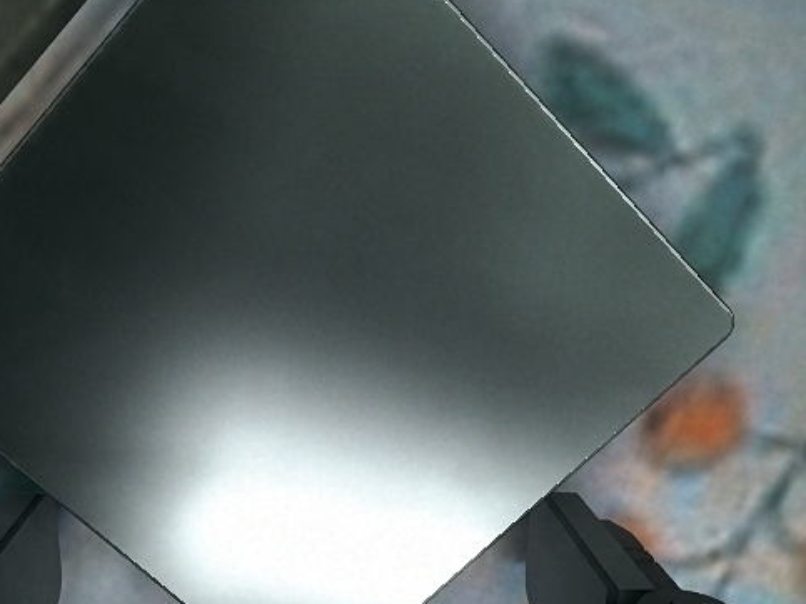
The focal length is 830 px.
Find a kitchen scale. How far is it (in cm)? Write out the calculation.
Pixel: (212, 302)
Edge pixels: (51, 496), (455, 4)
Apparent span = √((455 − 51)² + (496 − 4)²) = 637 px
Real span ≈ 9.7 cm
Depth = focal length × real span / apparent span = 830 × 9.7 / 637 = 12.6 cm
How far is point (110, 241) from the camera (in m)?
0.125
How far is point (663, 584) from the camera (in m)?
0.120
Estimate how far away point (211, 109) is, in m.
0.120
